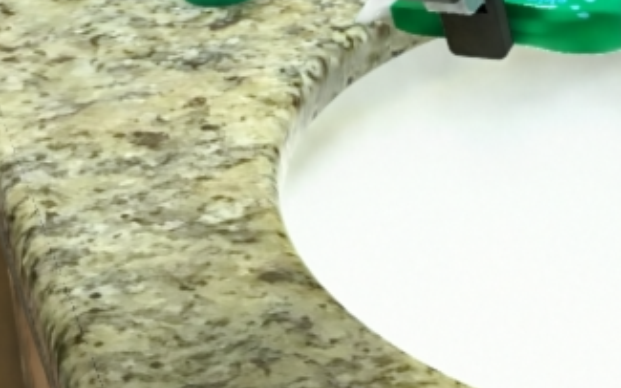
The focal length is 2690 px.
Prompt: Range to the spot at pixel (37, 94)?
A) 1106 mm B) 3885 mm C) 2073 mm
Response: A)

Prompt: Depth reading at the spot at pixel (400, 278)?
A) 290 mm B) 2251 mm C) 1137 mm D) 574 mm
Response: C)

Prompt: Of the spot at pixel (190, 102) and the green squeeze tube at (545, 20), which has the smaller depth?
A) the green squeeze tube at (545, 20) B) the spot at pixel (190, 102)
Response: A)

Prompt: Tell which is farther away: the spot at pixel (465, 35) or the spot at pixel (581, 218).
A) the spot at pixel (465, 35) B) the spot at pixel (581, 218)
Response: B)

